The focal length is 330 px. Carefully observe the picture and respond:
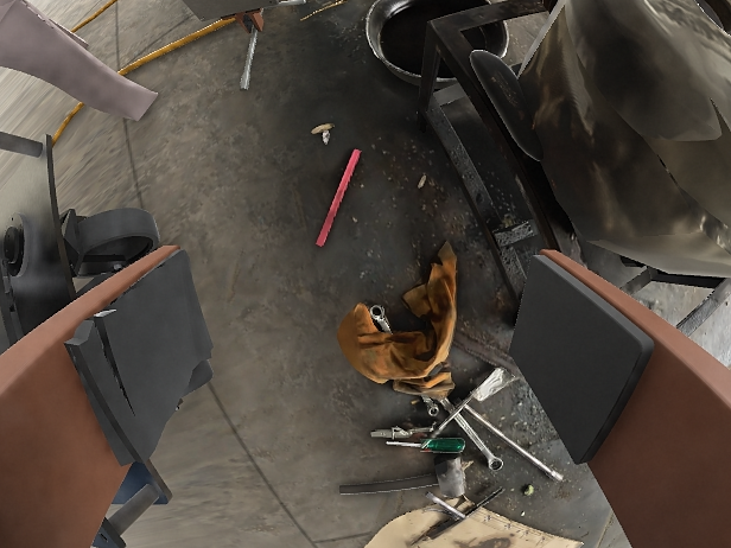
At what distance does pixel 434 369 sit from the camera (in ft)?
1.609

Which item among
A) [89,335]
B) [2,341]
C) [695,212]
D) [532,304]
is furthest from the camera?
[2,341]

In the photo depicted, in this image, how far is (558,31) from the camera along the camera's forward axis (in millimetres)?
132

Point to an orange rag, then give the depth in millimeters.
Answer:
(436,305), 488 millimeters

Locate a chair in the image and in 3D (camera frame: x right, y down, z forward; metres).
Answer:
(128, 101), at (-0.477, -0.345, 0.477)

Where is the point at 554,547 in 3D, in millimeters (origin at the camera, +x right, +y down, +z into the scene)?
(443, 648, 493)

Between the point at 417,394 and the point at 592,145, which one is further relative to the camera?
the point at 417,394

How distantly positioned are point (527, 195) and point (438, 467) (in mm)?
466

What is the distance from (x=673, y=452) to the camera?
0.079ft

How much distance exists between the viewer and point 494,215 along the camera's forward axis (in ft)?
1.370

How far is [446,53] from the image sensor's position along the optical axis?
0.824ft

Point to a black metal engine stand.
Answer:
[443,34]

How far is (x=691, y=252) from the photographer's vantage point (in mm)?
131

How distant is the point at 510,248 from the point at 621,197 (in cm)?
27.2

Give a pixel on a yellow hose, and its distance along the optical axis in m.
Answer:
[127,70], 0.526 m

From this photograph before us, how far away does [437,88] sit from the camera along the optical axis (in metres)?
0.466

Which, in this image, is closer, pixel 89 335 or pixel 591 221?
pixel 89 335

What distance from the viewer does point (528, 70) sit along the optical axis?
0.614 feet

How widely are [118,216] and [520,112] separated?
1.708 feet

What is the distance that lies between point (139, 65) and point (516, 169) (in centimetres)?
81.2

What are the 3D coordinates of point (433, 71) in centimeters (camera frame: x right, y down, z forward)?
(7.4, -22.1, 30.7)
